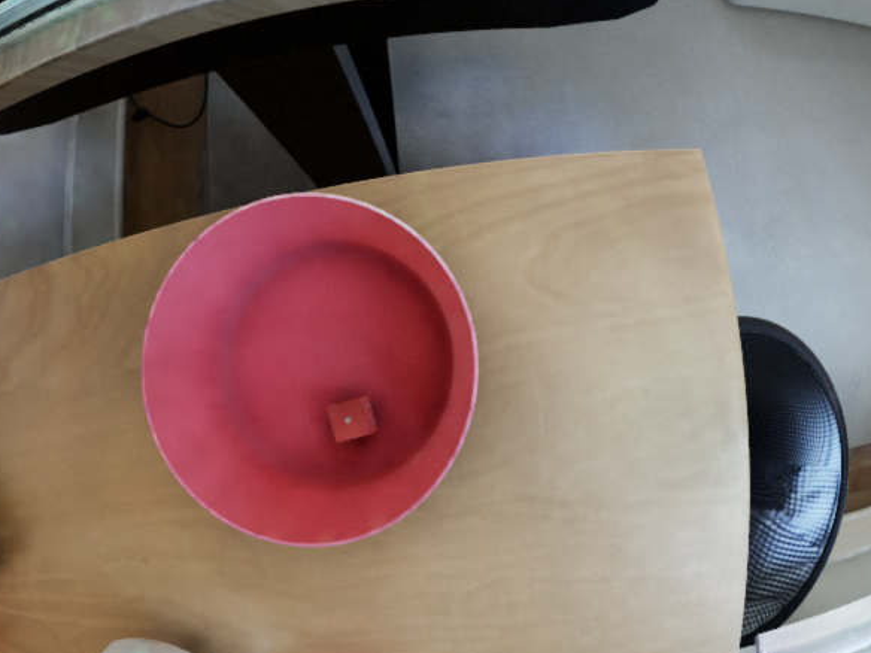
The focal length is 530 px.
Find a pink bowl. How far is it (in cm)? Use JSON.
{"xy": [258, 289], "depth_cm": 22.2}
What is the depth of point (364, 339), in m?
0.213
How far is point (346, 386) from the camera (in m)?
0.215
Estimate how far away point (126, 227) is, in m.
1.100
